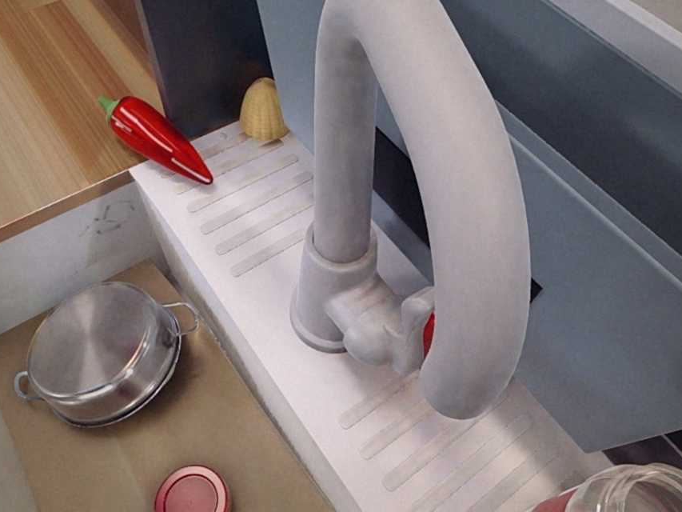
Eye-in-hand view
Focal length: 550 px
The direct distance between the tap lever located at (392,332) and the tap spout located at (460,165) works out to sixteen centimetres.
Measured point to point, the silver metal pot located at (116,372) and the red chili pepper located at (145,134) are fifteen centimetres apart.
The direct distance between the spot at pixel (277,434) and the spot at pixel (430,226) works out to thirty-one centimetres.
